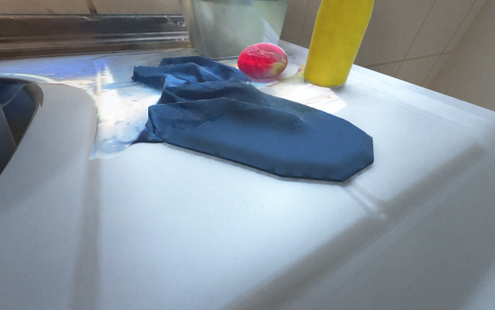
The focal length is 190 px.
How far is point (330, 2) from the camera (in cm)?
18.6
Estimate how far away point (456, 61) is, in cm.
102.4
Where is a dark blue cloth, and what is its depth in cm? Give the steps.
Location: (203, 101)
Edge pixels: (161, 93), (373, 155)
Apparent size = √((373 − 161)² + (155 − 93)²) = 221 px
True size ≈ 17.4 cm
Distance from the camera = focal length × true size ÷ apparent size = 190 × 17.4 ÷ 221 = 15.0 cm
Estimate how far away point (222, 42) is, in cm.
29.1
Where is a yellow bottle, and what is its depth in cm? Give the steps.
Location: (332, 65)
Edge pixels: (312, 35), (359, 46)
Apparent size = √((359 − 312)² + (46 − 35)²) = 48 px
True size ≈ 5.2 cm
Distance from the camera = focal length × true size ÷ apparent size = 190 × 5.2 ÷ 48 = 20.6 cm
